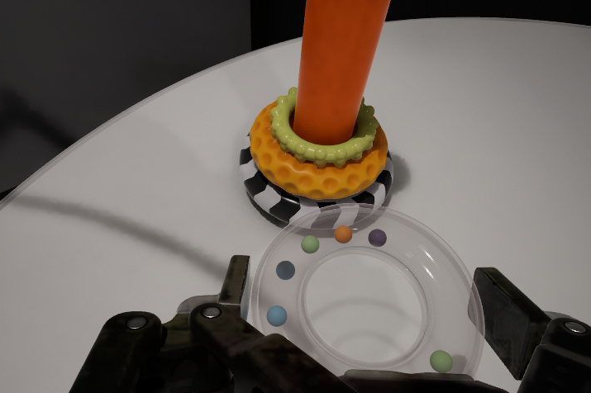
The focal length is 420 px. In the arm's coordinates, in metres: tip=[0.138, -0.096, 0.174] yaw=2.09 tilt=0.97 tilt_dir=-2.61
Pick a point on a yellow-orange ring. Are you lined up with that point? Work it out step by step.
Yellow-orange ring: at (341, 177)
Where the gripper would land, going straight down: (333, 334)
Error right in the picture ≈ 0.003 m
Error up in the picture ≈ 0.076 m
Picture right, in the arm's axes = (cos(yaw), sin(yaw)) = (cos(2.09), sin(2.09)) = (-0.496, 0.868)
Picture up, in the arm's axes = (-sin(yaw), cos(yaw)) = (-0.868, -0.496)
Move = error right × picture right + error up × picture up = 0.003 × (-0.496, 0.868) + 0.076 × (-0.868, -0.496) = (-0.067, -0.035) m
Goal = tip + move = (0.138, -0.096) + (-0.067, -0.035) = (0.071, -0.131) m
Length of the move = √((-0.067)² + (-0.035)²) = 0.076 m
Lined up (within 0.02 m)? 0.076 ≥ 0.02, so no
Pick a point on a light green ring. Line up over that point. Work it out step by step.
Light green ring: at (308, 152)
Where the gripper would land, going straight down: (333, 334)
Error right in the picture ≈ -0.017 m
Error up in the picture ≈ 0.085 m
Picture right, in the arm's axes = (cos(yaw), sin(yaw)) = (cos(2.09), sin(2.09)) = (-0.496, 0.868)
Picture up, in the arm's axes = (-sin(yaw), cos(yaw)) = (-0.868, -0.496)
Move = error right × picture right + error up × picture up = -0.017 × (-0.496, 0.868) + 0.085 × (-0.868, -0.496) = (-0.065, -0.057) m
Goal = tip + move = (0.138, -0.096) + (-0.065, -0.057) = (0.073, -0.153) m
Length of the move = √((-0.065)² + (-0.057)²) = 0.086 m
Already lined up (within 0.02 m)? 0.086 ≥ 0.02, so no
